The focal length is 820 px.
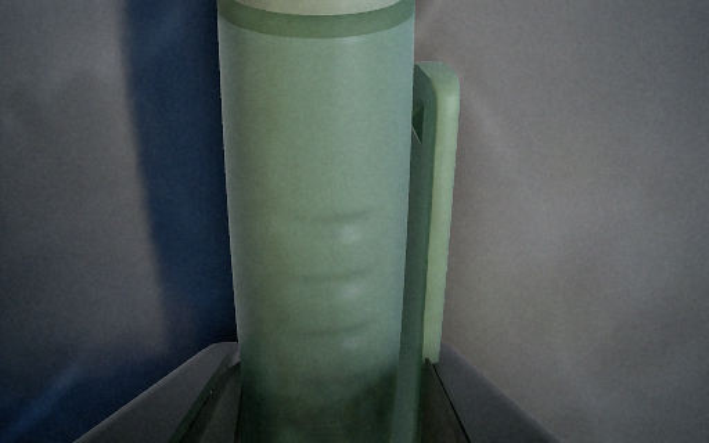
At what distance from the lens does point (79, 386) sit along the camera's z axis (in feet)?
0.270

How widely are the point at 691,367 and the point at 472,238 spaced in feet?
0.094

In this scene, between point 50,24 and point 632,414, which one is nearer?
point 50,24

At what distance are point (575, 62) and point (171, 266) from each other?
4.0 cm

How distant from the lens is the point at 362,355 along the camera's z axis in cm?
6.4

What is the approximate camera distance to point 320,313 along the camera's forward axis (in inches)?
2.37

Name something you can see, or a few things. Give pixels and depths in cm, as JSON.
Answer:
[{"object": "green pen cap", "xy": [375, 183], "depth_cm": 5.6}]

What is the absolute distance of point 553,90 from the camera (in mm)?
69

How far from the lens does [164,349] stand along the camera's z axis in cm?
8.0

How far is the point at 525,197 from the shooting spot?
74 millimetres

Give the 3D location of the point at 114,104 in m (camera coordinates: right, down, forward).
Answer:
(-0.020, -0.010, 0.068)

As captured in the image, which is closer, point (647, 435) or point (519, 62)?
point (519, 62)

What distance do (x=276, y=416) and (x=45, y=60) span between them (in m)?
0.034

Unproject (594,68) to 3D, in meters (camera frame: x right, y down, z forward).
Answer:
(0.020, -0.013, 0.068)

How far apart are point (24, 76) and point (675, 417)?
7.3 centimetres

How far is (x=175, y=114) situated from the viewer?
2.70 inches

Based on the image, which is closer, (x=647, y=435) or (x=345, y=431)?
(x=345, y=431)

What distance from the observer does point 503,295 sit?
79 millimetres
